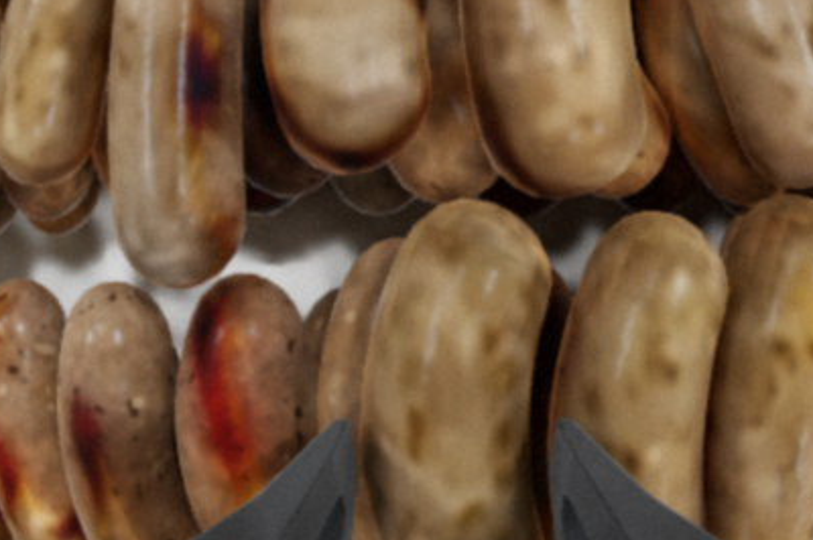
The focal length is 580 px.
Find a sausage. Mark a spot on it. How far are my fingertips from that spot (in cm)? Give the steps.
Where the fingertips would meet: pixel (452, 444), depth: about 11.1 cm
Sausage: pixel (423, 518), depth: about 10.1 cm
Ahead = object depth - fingertip depth = 10.1 - 11.1 = -1.0 cm
Right of the fingertips: about -0.5 cm
Down from the fingertips: about 1.2 cm
Total distance = sqrt(ahead^2 + right^2 + down^2) = sqrt((-1.0)^2 + (-0.5)^2 + 1.2^2) = 1.6 cm
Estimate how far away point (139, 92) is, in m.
0.10
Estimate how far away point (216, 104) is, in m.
0.10
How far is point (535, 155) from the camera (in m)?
0.10
